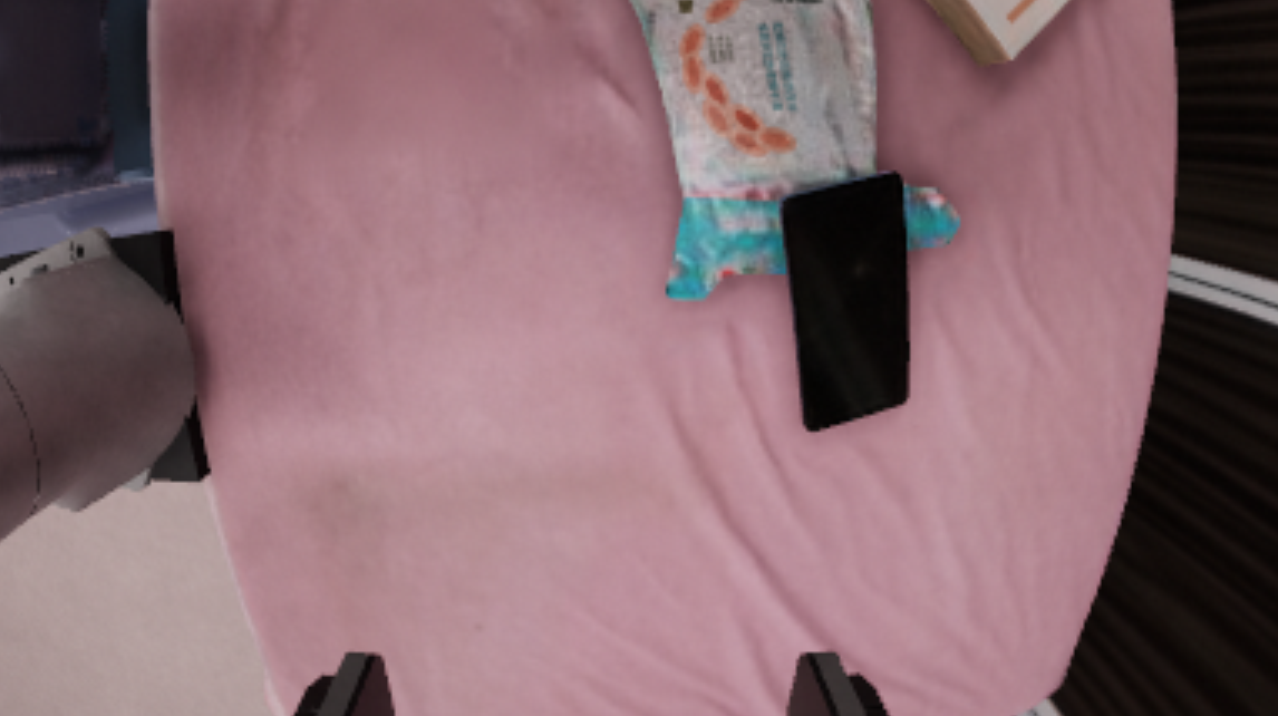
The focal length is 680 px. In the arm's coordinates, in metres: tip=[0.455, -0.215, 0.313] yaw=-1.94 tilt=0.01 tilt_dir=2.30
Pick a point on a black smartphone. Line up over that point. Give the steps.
Black smartphone: at (828, 302)
Where the gripper would land: (591, 347)
Offset right in the image ≈ 0.135 m
Offset up in the image ≈ 0.032 m
Image right, in the arm's axes = (cos(yaw), sin(yaw)) = (cos(-1.94), sin(-1.94)) = (-0.361, -0.933)
Image up, in the arm's axes = (-sin(yaw), cos(yaw)) = (0.933, -0.361)
Move = offset right · image right + offset up · image up = 0.135 · (-0.361, -0.933) + 0.032 · (0.933, -0.361) = (-0.019, -0.138) m
Goal = tip + move = (0.455, -0.215) + (-0.019, -0.138) = (0.436, -0.353) m
Distance to move = √((-0.019)² + (-0.138)²) = 0.139 m
Lined up to begin with (within 0.02 m)? 0.139 ≥ 0.02, so no
